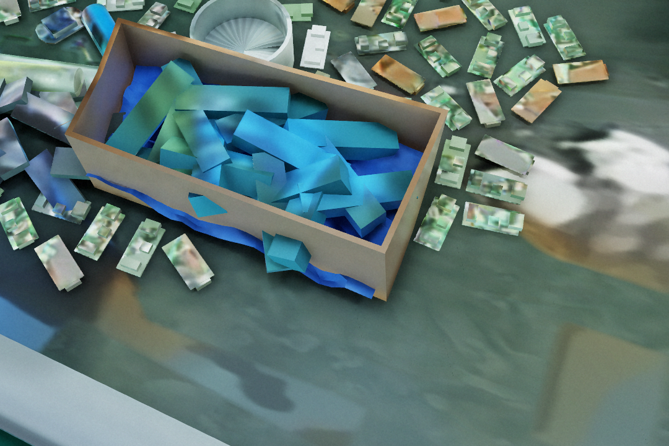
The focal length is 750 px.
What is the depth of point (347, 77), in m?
0.464
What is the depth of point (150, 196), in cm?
41.3
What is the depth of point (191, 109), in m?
0.411
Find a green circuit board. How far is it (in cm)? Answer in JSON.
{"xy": [20, 231], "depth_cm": 42.3}
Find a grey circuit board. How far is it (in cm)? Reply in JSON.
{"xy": [502, 153], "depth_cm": 43.4}
